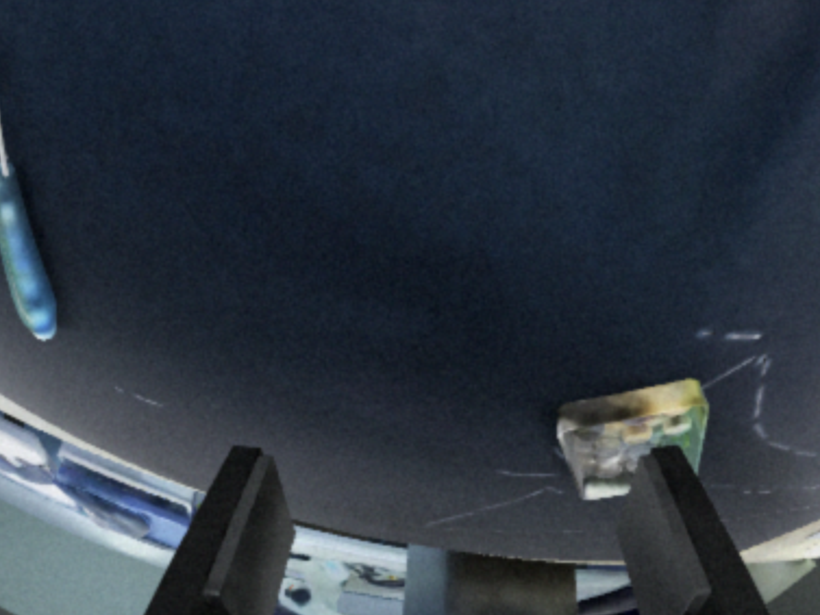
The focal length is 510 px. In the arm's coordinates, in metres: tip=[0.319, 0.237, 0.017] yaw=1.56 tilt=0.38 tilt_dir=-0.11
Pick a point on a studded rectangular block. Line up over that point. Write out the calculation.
Studded rectangular block: at (607, 455)
Where the gripper would land: (464, 283)
Offset right in the image ≈ 0.068 m
Offset up in the image ≈ -0.100 m
Image right, in the arm's axes = (cos(yaw), sin(yaw)) = (cos(1.56), sin(1.56)) = (0.011, 1.000)
Image up, in the arm's axes = (-sin(yaw), cos(yaw)) = (-1.000, 0.011)
Move = offset right × image right + offset up × image up = 0.068 × (0.011, 1.000) + (-0.100) × (-1.000, 0.011) = (0.101, 0.067) m
Goal = tip + move = (0.319, 0.237) + (0.101, 0.067) = (0.420, 0.304) m
Distance to move = √(0.101² + 0.067²) = 0.121 m
Lined up before moving (within 0.02 m)? 0.121 ≥ 0.02, so no
